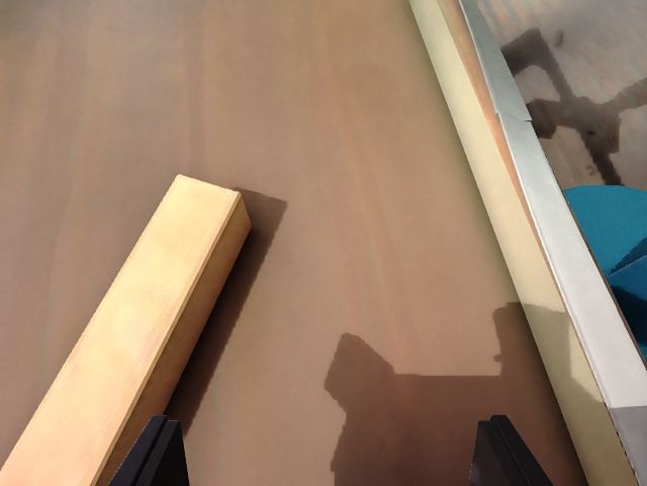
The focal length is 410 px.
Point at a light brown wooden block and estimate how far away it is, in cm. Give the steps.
Position in the image: (161, 327)
Opposite edges: (90, 321), (180, 375)
Apparent size = sqrt((180 - 90)^2 + (375 - 321)^2) = 105 px
Physical size: about 4.5 cm
Distance = focal length * physical size / apparent size = 410 * 4.5 / 105 = 17.6 cm
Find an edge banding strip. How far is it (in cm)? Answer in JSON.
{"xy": [630, 415], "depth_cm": 14.7}
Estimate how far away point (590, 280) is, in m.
0.170
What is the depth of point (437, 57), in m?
0.263
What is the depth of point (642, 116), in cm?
131.4
